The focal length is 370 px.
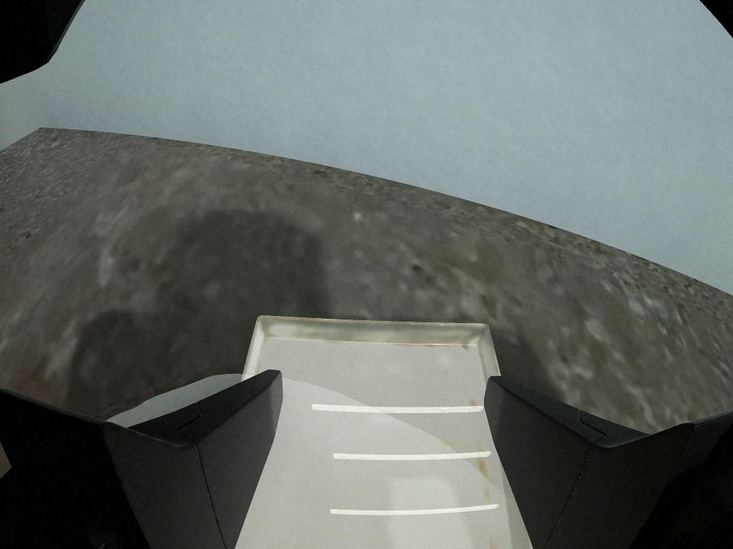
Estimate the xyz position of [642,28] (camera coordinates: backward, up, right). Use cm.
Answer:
(-12.0, 12.3, 13.7)

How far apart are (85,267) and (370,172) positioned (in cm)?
18.8

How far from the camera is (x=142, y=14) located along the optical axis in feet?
0.715

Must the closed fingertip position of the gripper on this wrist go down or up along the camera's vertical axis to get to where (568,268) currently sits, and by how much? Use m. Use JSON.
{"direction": "up", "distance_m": 0.039}

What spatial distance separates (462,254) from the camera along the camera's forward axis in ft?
0.610

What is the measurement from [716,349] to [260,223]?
269mm

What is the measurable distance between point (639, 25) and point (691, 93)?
1.79 inches

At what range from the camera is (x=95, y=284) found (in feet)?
0.515

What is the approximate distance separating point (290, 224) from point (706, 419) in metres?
0.193

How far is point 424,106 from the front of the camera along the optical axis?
200mm

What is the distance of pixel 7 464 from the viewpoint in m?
0.082

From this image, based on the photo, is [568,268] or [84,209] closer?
[568,268]

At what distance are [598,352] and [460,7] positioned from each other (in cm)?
18.2

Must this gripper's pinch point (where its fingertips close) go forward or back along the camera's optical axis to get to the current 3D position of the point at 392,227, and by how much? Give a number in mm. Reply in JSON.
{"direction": "forward", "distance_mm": 92}

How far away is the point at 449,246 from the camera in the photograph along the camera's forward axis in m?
0.190

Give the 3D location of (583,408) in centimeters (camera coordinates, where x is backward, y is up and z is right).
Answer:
(-12.1, -5.2, 8.4)

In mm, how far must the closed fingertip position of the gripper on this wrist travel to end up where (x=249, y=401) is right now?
44

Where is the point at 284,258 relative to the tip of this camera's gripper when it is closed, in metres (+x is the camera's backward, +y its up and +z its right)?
(-0.069, 0.043, -0.046)

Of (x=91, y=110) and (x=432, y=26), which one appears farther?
(x=91, y=110)

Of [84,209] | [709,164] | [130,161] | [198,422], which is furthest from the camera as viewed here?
[130,161]

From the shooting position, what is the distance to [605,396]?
0.124 meters

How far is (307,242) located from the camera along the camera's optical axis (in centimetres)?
18.7

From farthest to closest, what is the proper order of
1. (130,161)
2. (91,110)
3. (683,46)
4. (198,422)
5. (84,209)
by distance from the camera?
(91,110)
(130,161)
(84,209)
(683,46)
(198,422)

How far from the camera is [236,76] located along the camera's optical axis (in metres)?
0.231

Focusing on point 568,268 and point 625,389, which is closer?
point 625,389

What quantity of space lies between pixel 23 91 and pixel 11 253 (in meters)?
0.433

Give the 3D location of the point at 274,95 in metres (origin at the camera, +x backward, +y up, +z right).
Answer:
(-0.231, 0.124, -0.063)
